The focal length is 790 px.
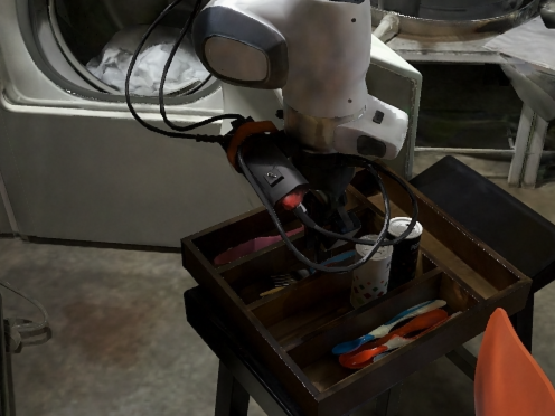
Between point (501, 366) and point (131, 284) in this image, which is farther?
point (131, 284)

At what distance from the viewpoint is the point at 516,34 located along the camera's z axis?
1.971m

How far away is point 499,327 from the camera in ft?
1.741

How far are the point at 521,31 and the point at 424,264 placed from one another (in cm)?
122.3

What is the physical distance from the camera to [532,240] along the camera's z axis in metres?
1.017

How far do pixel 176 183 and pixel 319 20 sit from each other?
3.833ft

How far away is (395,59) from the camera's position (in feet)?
3.433

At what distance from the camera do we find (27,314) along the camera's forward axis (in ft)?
6.105

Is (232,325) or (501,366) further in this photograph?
(232,325)

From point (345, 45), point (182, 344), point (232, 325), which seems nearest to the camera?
point (345, 45)

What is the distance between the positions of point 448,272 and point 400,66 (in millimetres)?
282

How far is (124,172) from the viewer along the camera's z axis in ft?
6.069

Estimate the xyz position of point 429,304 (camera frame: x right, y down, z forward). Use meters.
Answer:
(0.177, 0.113, 0.924)

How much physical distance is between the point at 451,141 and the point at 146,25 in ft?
3.149

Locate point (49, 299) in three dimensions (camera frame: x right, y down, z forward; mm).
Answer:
(-534, 214, 1897)

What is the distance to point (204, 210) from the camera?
6.218 feet

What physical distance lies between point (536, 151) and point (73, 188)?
3.916 ft

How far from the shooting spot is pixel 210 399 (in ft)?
5.473

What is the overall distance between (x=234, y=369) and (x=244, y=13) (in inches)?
15.76

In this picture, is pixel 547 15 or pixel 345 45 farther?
pixel 547 15

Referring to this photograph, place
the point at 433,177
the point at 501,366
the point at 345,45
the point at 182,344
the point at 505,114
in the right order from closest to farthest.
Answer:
the point at 501,366, the point at 345,45, the point at 433,177, the point at 182,344, the point at 505,114

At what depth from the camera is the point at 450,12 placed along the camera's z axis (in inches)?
78.73

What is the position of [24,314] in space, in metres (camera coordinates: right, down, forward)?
(-0.582, 0.245, 1.861)
